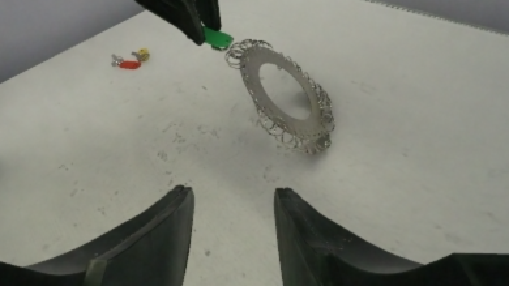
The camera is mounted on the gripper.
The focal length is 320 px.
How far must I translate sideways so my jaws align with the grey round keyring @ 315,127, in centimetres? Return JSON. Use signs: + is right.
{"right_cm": 9.2}
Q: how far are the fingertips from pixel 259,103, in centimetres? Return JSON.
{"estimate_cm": 20.0}
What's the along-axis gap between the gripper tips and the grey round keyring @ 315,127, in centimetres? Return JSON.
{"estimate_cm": 18.6}
